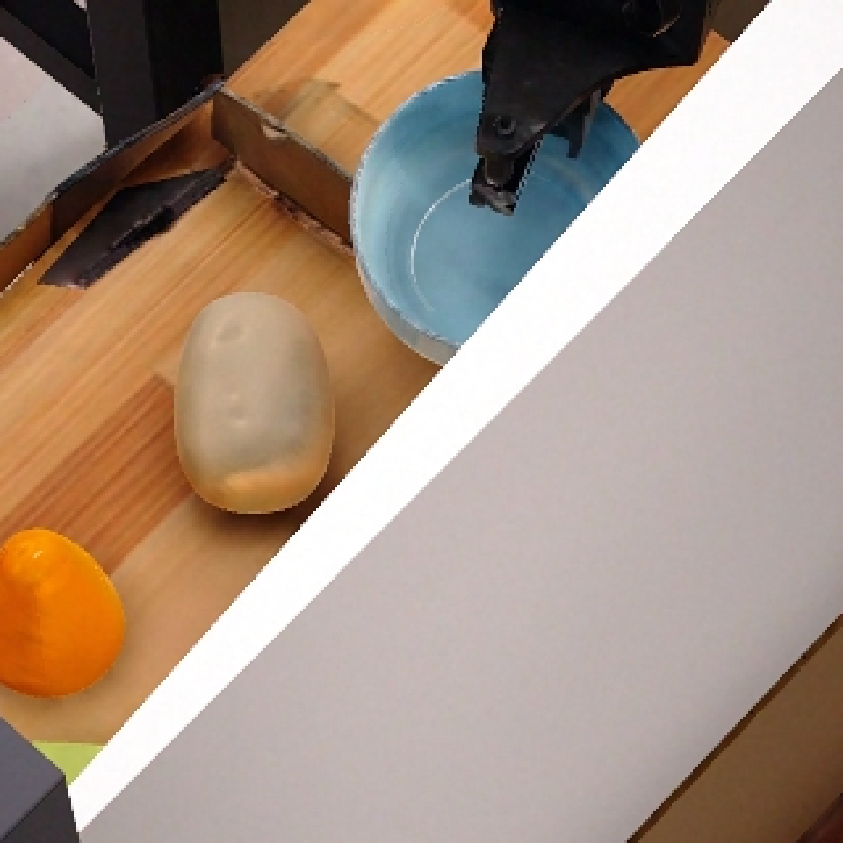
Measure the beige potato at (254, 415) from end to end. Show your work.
Real size ≈ 5.5 cm
Endpoints: (254, 293), (254, 513)
Size in pixels = 513 - 293 = 220 px
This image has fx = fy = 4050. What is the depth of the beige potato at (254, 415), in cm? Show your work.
Distance from the camera = focal length · real size / size in pixels = 4050 · 5.5 / 220 = 101.2 cm
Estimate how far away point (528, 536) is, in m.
0.630
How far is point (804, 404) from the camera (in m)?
0.710
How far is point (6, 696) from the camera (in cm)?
99.5
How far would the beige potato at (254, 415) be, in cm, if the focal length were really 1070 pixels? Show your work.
Distance from the camera = focal length · real size / size in pixels = 1070 · 5.5 / 220 = 26.8 cm
